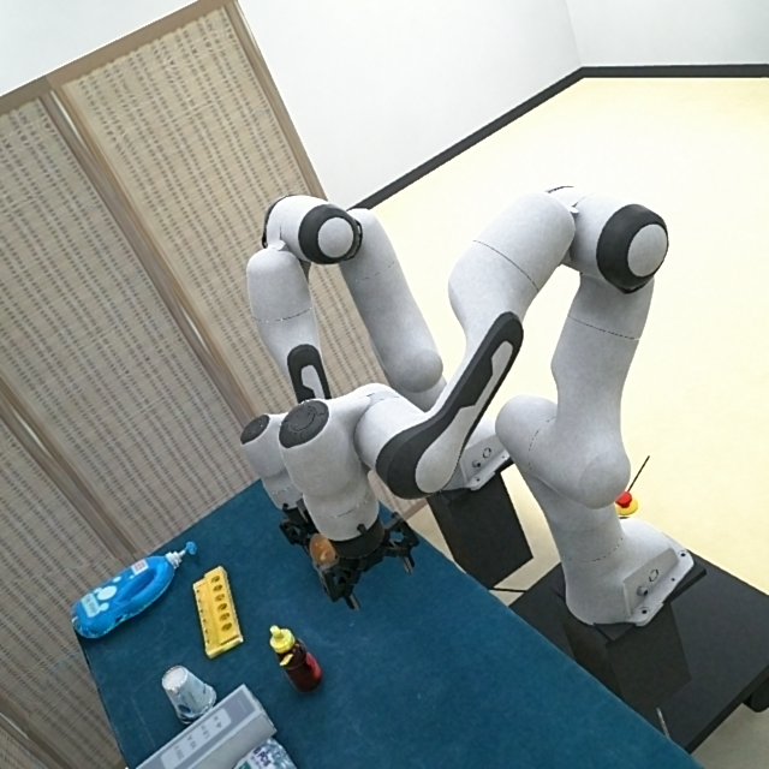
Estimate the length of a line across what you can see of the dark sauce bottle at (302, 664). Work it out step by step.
Actual size ≈ 5.4 cm
Edges: (287, 675), (313, 657)
Size in the image = √((313 − 287)² + (675 − 657)²) = 32 px
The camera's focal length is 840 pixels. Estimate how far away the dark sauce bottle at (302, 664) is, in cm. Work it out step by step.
Depth = focal length × actual size / size in the image = 840 × 5.4 / 32 = 141.8 cm
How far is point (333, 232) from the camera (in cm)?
139.0
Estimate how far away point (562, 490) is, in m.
1.185
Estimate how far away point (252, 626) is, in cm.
168.7
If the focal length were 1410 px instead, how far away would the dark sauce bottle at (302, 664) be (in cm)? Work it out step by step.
Depth = focal length × actual size / size in the image = 1410 × 5.4 / 32 = 237.9 cm
